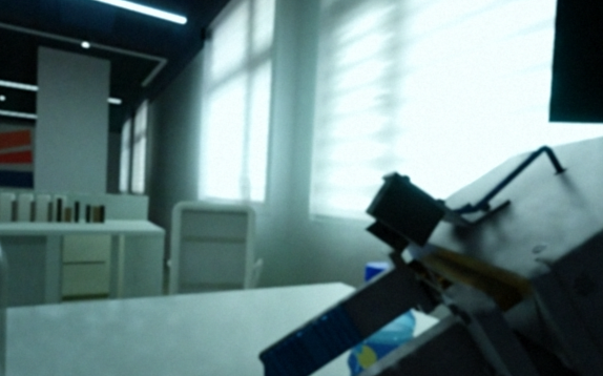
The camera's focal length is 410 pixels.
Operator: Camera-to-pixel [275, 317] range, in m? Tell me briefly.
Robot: 0.925 m, roughly.
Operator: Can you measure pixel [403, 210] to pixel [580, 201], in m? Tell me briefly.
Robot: 0.057 m or so.
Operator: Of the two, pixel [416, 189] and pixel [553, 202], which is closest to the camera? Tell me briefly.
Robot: Pixel [553, 202].
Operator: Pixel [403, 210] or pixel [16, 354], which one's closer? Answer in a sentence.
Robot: Pixel [403, 210] is nearer.
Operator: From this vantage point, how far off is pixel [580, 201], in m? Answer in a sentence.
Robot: It's roughly 0.109 m from the lens.
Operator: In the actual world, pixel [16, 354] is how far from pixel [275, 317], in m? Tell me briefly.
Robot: roughly 0.459 m
